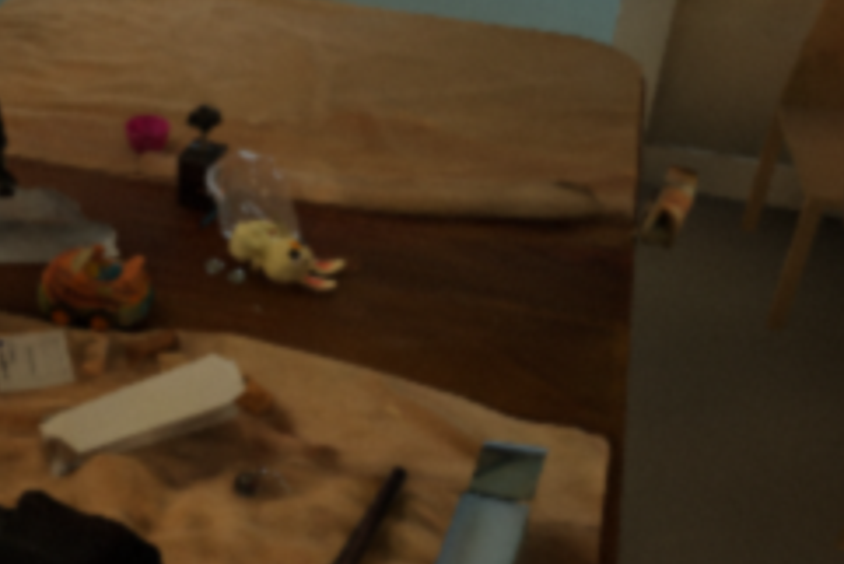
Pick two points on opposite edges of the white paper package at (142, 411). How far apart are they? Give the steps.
True size ≈ 19.5 cm
Opposite edges: (46, 444), (241, 379)
Size in pixels = √((241 - 46)² + (444 - 379)²) = 206 px
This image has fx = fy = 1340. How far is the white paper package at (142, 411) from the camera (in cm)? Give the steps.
Distance from the camera = focal length × true size / size in pixels = 1340 × 19.5 / 206 = 126.8 cm
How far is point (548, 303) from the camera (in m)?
1.535
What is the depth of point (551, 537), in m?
1.220
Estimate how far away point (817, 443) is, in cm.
248.9
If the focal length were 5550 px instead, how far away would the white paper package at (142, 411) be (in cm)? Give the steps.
Distance from the camera = focal length × true size / size in pixels = 5550 × 19.5 / 206 = 525.4 cm
